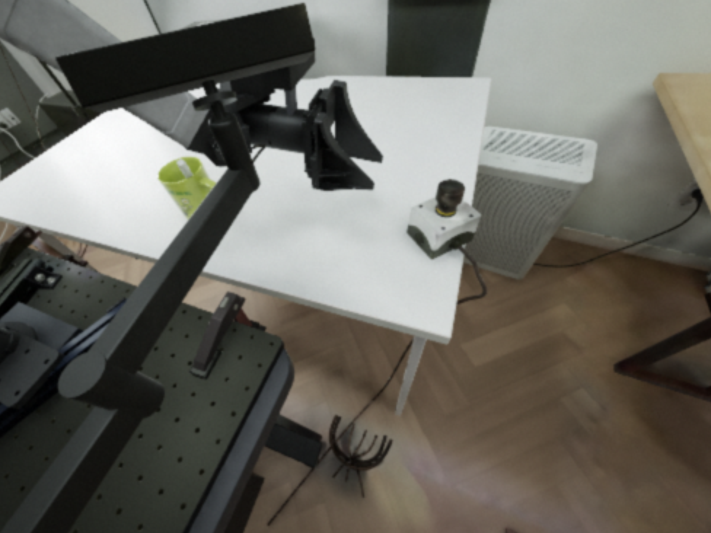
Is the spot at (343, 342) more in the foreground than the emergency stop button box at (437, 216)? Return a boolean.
False
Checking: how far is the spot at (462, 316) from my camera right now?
About 48.4 inches
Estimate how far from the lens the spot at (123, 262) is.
About 58.2 inches
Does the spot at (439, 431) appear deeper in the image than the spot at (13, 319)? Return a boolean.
True
